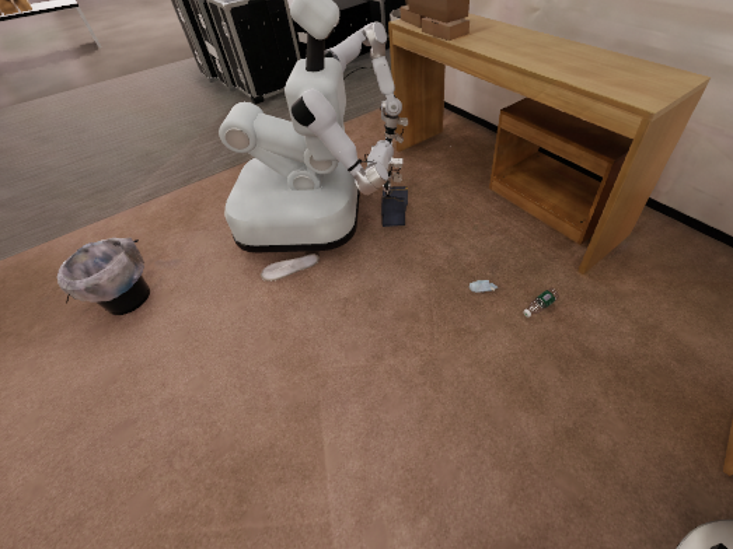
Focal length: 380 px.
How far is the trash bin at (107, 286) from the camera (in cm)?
162.9
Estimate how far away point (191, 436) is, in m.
1.296
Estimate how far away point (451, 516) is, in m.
1.103
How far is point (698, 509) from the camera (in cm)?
108.7
